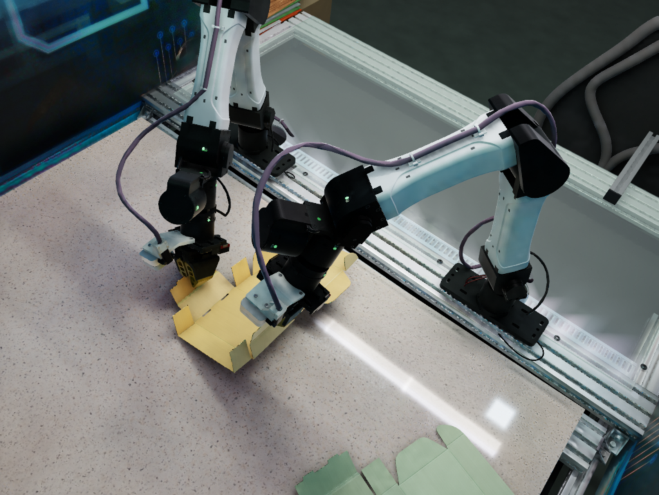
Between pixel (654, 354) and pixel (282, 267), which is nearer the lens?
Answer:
pixel (282, 267)
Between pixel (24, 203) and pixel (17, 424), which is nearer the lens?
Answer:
pixel (17, 424)
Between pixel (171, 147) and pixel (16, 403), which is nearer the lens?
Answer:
pixel (16, 403)
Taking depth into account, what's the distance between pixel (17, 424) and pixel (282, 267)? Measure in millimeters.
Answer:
465mm
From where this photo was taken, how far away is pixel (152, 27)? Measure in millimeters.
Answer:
1290mm
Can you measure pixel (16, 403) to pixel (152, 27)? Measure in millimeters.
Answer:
838mm
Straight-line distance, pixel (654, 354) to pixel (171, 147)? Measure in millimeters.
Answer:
1056mm
